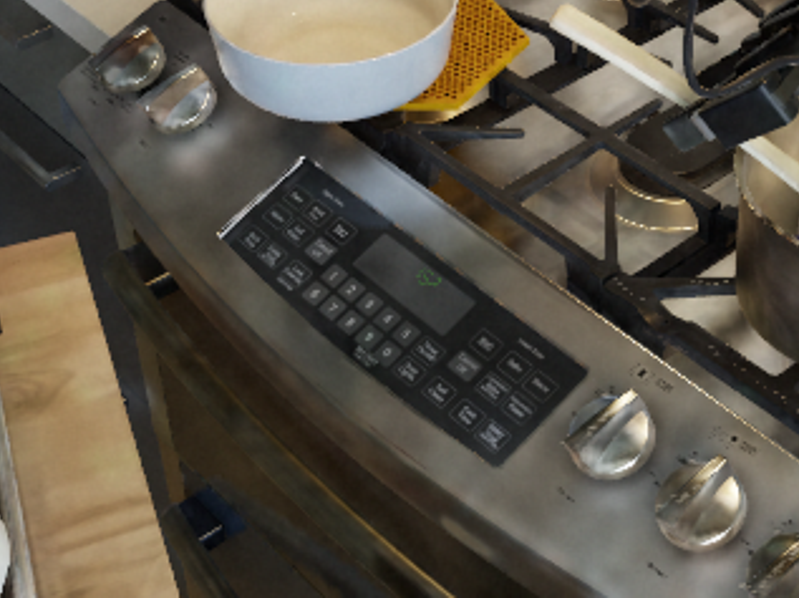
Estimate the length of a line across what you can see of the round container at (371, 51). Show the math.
Real size ≈ 18.2 cm
Edges: (209, 26), (453, 26)
Size in the image = 453 - 209 = 244 px
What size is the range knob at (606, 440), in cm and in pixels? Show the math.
Real size ≈ 5.3 cm
Edges: (576, 464), (647, 411)
Size in the image = sqrt((647 - 576)^2 + (464 - 411)^2) = 89 px
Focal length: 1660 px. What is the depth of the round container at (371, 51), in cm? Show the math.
Depth = focal length * real size / size in the image = 1660 * 18.2 / 244 = 123.8 cm
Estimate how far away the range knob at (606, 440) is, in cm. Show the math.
Depth = focal length * real size / size in the image = 1660 * 5.3 / 89 = 98.9 cm
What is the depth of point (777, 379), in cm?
98.4
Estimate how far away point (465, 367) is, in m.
1.039
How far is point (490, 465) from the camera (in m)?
0.986
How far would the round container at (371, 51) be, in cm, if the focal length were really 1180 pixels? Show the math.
Depth = focal length * real size / size in the image = 1180 * 18.2 / 244 = 88.0 cm
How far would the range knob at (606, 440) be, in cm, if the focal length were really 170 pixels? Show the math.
Depth = focal length * real size / size in the image = 170 * 5.3 / 89 = 10.1 cm
